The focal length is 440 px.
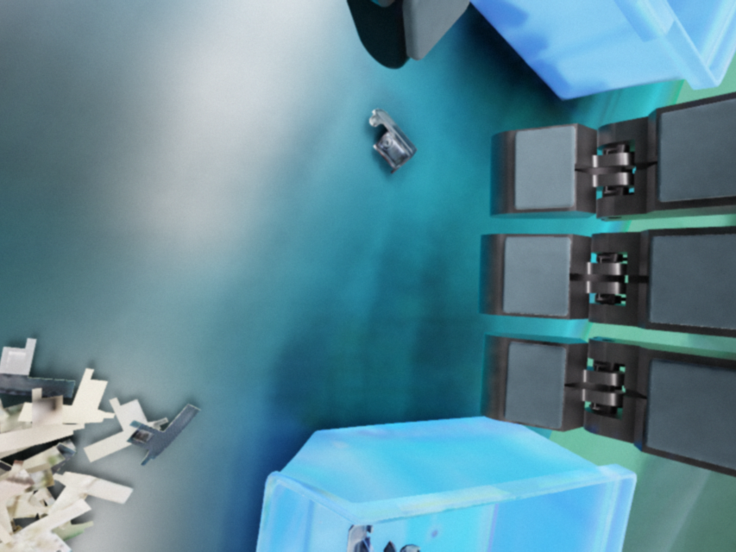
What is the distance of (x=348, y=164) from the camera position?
0.170 metres

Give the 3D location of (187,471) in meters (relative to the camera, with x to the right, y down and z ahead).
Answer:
(-0.066, 0.071, 0.162)

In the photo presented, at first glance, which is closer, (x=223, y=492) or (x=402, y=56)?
(x=402, y=56)

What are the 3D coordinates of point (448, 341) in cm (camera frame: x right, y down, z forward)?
(3.8, 3.1, 20.3)

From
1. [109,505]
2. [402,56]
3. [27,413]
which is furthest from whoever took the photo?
[109,505]

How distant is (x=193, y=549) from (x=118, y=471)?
0.044 metres

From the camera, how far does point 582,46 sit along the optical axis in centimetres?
16.9

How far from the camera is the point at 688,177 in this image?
0.341ft

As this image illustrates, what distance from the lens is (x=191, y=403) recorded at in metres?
0.159

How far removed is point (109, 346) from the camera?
145 mm

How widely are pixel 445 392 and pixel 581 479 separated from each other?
0.069 m

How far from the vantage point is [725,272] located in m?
0.100

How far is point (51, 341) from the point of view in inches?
5.46

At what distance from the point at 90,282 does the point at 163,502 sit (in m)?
0.083

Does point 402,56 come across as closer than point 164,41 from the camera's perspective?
Yes

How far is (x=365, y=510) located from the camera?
0.119 meters

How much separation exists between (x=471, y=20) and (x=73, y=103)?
0.495 ft
